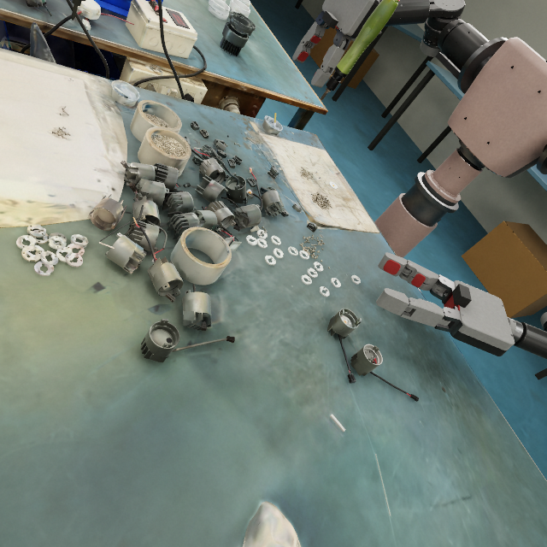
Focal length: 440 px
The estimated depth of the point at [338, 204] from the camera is 1207 mm.
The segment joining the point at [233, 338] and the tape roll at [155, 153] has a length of 402 mm.
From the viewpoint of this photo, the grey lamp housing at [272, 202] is 976 mm away.
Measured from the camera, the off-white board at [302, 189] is 1154 mm away.
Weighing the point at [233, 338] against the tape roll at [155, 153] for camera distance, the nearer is the point at [233, 338].
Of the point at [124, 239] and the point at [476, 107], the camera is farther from the point at [476, 107].
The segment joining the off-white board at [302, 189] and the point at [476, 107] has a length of 528 mm.
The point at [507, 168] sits 1190 mm from the camera.
